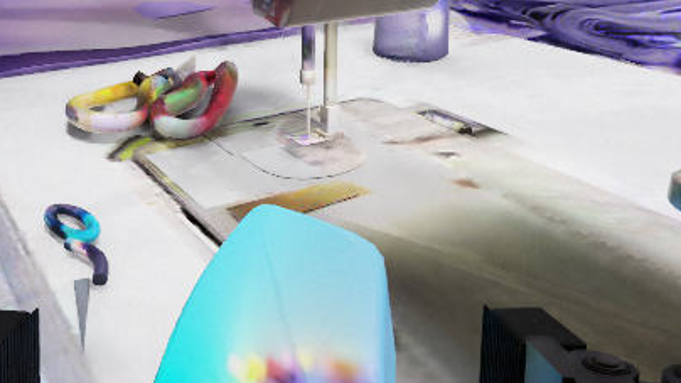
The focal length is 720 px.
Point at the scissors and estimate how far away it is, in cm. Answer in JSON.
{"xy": [225, 78], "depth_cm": 45.2}
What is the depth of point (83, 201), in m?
0.35
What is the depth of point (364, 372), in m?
0.16
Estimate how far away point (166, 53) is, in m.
0.61
